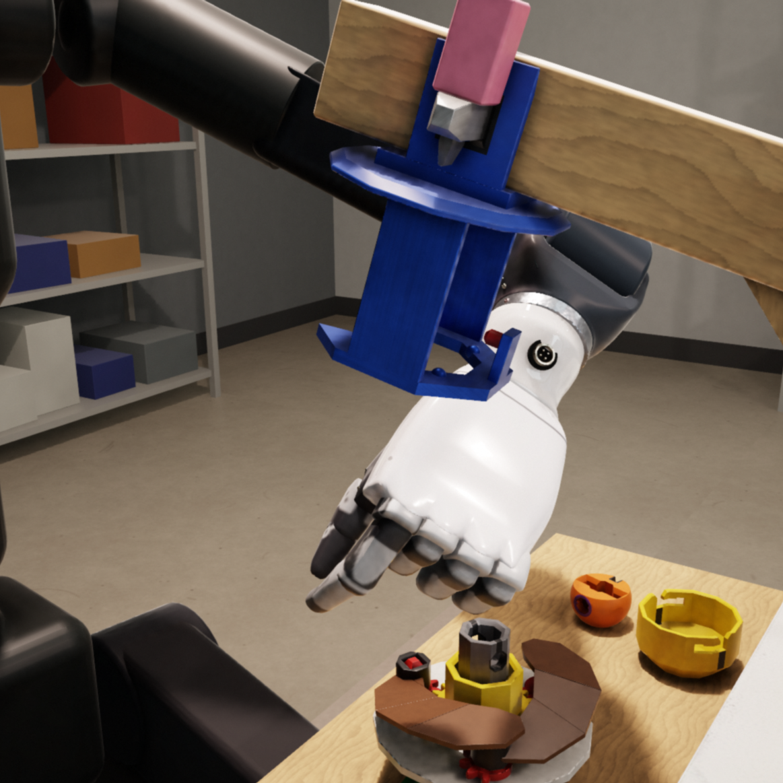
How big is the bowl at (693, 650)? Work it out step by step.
True size ≈ 7.1 cm
Endpoints: (636, 628), (740, 638)
Size in pixels = √((740 − 636)² + (638 − 628)²) = 104 px
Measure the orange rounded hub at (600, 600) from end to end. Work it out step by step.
True size ≈ 4.7 cm
Endpoints: (570, 600), (631, 600)
Size in pixels = 631 − 570 = 61 px
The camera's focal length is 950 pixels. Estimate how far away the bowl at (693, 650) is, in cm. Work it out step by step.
Distance from the camera = focal length × true size / size in pixels = 950 × 7.1 / 104 = 64.9 cm
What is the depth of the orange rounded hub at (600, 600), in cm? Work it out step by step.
Distance from the camera = focal length × true size / size in pixels = 950 × 4.7 / 61 = 73.2 cm
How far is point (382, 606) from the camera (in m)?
2.122
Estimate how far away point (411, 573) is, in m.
0.439
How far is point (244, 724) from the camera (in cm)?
80.7
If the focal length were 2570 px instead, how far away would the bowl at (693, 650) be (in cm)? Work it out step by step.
Distance from the camera = focal length × true size / size in pixels = 2570 × 7.1 / 104 = 175.5 cm
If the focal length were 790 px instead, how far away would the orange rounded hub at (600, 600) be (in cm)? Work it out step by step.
Distance from the camera = focal length × true size / size in pixels = 790 × 4.7 / 61 = 60.9 cm
